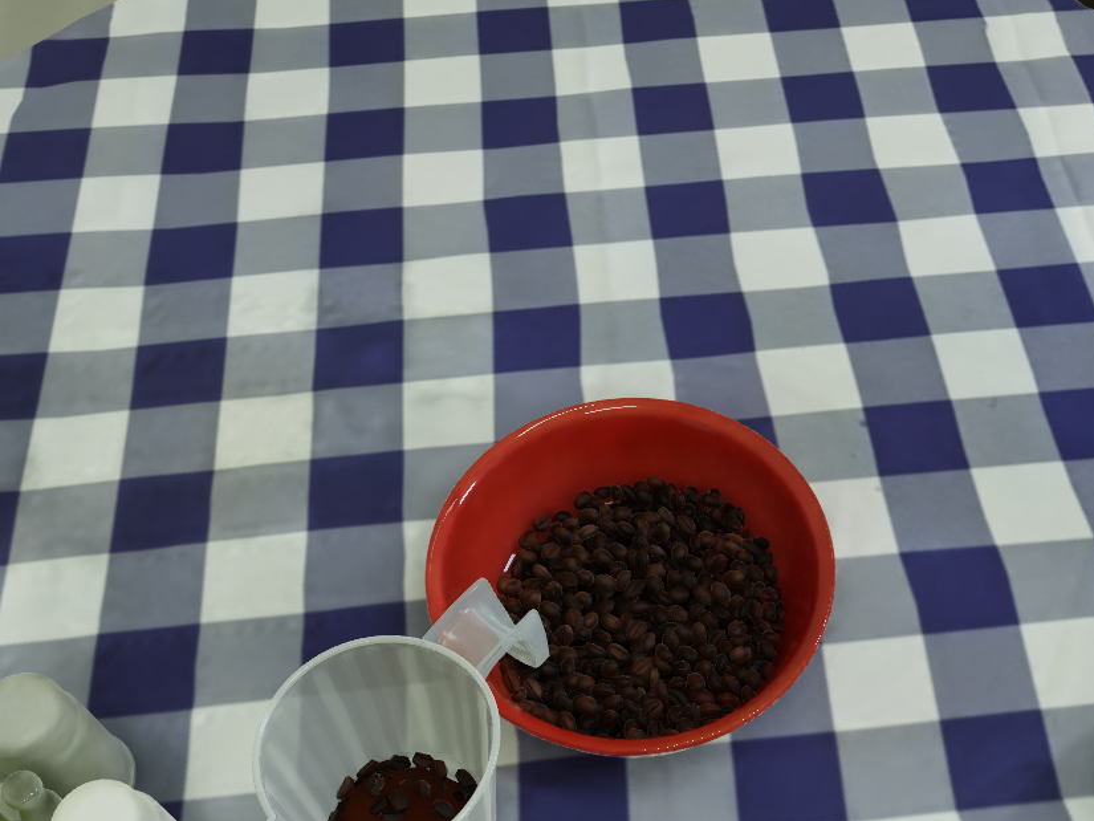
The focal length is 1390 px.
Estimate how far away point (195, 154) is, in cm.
76.7
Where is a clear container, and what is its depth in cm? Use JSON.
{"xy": [415, 710], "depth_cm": 53.4}
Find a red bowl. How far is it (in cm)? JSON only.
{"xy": [755, 480], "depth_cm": 59.1}
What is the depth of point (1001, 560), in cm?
61.7
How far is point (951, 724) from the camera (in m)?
0.571
